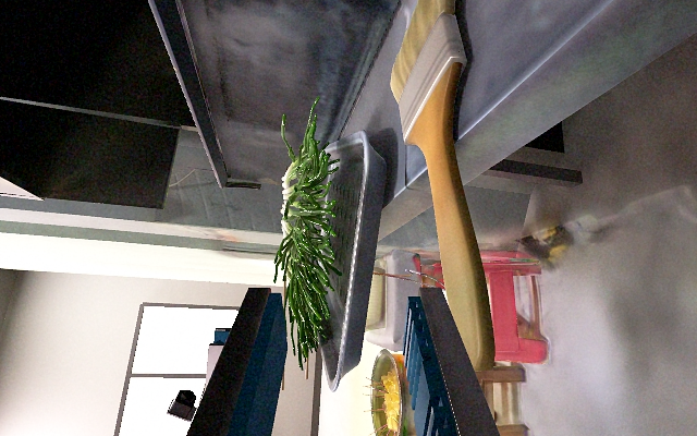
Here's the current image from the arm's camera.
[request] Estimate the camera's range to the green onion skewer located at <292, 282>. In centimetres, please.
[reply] It's about 34.9 cm away.
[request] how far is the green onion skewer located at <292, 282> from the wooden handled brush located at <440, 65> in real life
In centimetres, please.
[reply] It's about 25.3 cm.
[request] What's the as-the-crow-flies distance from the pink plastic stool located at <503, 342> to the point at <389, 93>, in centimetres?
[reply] I get 96.4 cm.
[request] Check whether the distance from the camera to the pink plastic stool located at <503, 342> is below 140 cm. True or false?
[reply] true
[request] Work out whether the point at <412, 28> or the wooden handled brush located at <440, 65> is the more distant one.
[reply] I think the point at <412, 28>.
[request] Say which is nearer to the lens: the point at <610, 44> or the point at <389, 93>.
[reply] The point at <610, 44>.
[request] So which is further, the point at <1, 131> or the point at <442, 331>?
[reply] The point at <1, 131> is further away.
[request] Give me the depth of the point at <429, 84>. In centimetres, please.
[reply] Looks like 16.7 cm.
